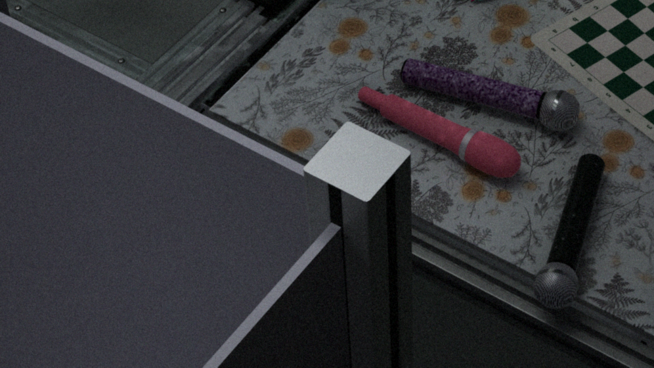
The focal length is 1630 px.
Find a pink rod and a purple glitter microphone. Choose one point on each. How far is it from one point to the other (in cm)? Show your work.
Pink rod: pixel (437, 131), depth ≈ 208.0 cm
Purple glitter microphone: pixel (542, 107), depth ≈ 209.5 cm
Gap in the image plane ≈ 13.8 cm
Depth gap = 209.5 − 208.0 = 1.5 cm
Total distance = √(gap in the image plane² + depth gap²) = √(13.8² + 1.5²) = 13.9 cm
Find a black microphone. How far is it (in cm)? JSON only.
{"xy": [551, 290], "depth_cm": 190.4}
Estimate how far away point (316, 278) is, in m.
0.832
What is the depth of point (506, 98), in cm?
211.3
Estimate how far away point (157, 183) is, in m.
0.953
